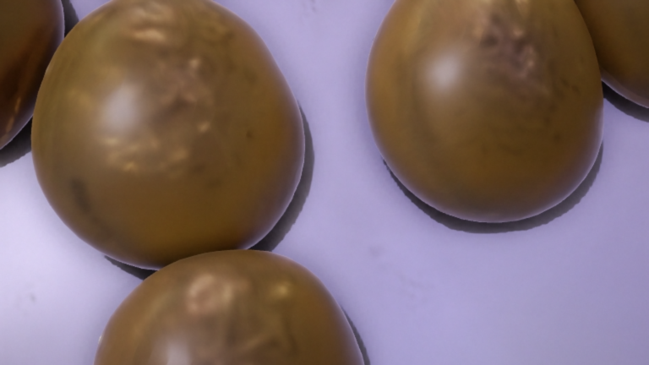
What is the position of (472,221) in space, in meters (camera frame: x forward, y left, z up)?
(0.222, -0.039, -0.010)

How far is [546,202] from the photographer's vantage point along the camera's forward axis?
0.692 feet

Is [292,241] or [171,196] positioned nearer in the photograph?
[171,196]

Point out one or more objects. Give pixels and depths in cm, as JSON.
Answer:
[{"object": "dough ball", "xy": [224, 146], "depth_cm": 18.8}]

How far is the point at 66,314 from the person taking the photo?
206mm

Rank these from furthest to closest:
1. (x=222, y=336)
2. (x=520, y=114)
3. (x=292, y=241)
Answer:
(x=292, y=241) → (x=520, y=114) → (x=222, y=336)

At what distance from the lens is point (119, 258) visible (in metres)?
0.193

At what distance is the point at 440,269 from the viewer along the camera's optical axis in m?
0.218

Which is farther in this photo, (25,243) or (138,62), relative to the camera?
(25,243)

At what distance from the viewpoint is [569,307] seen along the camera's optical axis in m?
0.218

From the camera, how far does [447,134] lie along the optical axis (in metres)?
0.194

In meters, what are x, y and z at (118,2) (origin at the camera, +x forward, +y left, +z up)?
(0.196, 0.047, 0.041)

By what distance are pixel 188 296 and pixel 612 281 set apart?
0.113 m

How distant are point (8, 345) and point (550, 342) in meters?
0.133

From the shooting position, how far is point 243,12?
23.0 cm

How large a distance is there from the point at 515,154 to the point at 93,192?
0.313 feet

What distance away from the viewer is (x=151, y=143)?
18.3 cm

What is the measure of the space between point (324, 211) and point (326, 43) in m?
0.047
